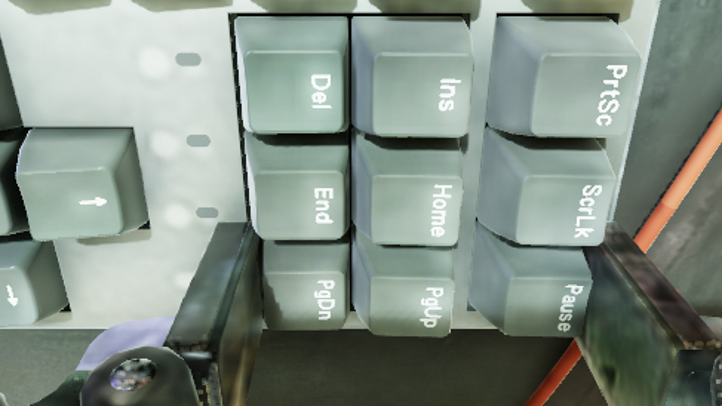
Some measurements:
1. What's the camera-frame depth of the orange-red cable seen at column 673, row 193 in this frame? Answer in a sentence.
From the viewpoint of this photo, the orange-red cable seen at column 673, row 193 is 13.4 centimeters away.
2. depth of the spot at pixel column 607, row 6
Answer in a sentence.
The spot at pixel column 607, row 6 lies at roughly 9.3 centimeters from the camera.
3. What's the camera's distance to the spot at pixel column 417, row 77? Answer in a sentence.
In camera coordinates, the spot at pixel column 417, row 77 has a depth of 8.5 centimeters.
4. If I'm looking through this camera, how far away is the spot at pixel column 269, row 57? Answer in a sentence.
The camera is separated from the spot at pixel column 269, row 57 by 8.5 centimeters.
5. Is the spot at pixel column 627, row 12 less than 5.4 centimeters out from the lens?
No.
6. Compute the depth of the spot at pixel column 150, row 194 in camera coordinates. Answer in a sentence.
The spot at pixel column 150, row 194 has a depth from the camera of 10.6 centimeters.
